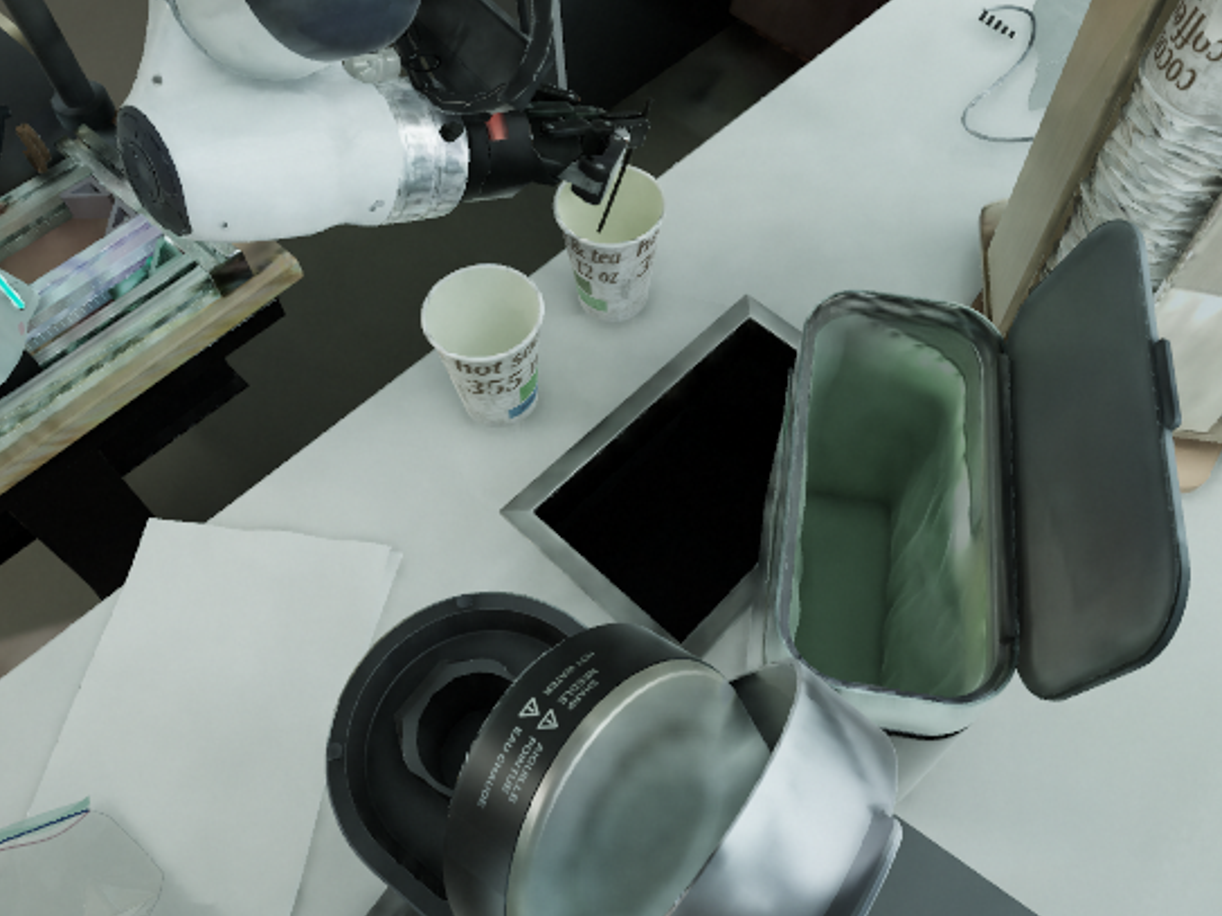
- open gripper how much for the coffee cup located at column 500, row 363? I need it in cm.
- Looks like 8.3 cm.
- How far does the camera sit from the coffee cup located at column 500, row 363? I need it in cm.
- Maybe 74.5 cm.
